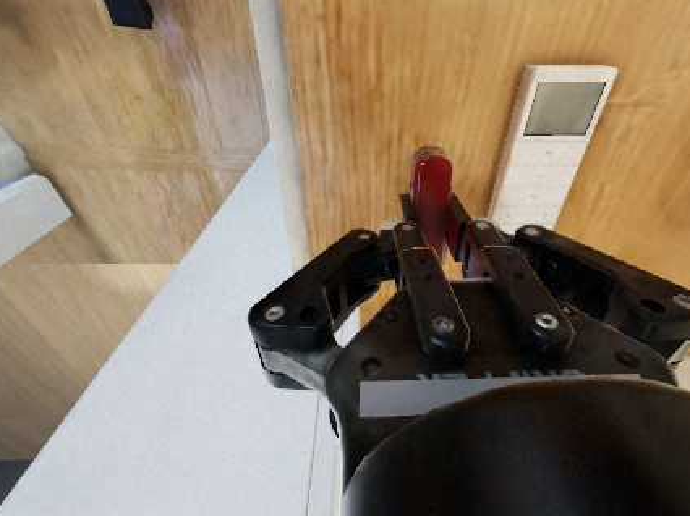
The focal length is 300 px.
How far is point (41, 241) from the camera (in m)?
1.09
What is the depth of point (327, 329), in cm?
8.2
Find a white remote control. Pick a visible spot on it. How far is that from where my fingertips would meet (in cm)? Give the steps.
Where the fingertips would meet: at (427, 208), depth ≈ 17.1 cm
White remote control: at (545, 162), depth ≈ 17.4 cm
Forward = object depth − fingertip depth = 17.4 − 17.1 = 0.3 cm
Right of the fingertips ≈ 6.9 cm
Down from the fingertips ≈ -2.7 cm
Distance = √(forward² + right² + down²) = √(0.3² + 6.9² + (-2.7)²) = 7.4 cm
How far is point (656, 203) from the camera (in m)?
0.21
